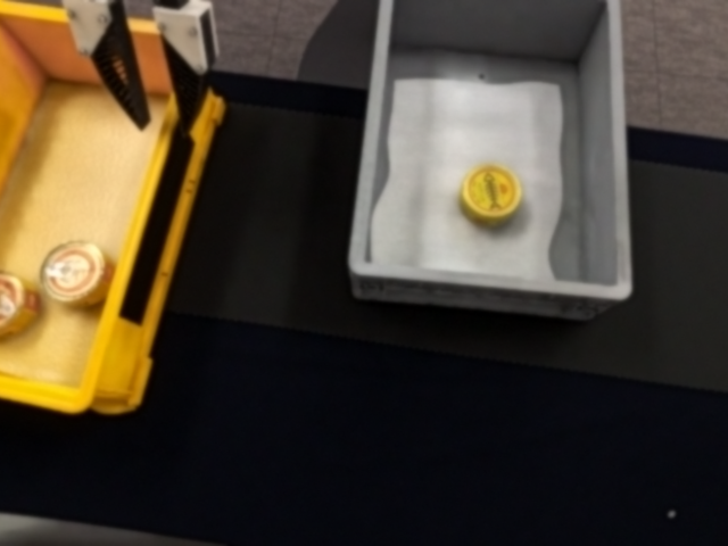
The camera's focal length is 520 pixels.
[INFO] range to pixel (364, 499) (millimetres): 580
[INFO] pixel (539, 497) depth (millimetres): 577
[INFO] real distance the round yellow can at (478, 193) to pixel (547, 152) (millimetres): 135
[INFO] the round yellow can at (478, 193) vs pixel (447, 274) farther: round yellow can at (478, 193)
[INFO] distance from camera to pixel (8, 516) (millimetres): 920
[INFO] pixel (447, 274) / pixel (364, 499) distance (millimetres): 270
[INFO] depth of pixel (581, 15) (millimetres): 659
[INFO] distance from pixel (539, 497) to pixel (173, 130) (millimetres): 579
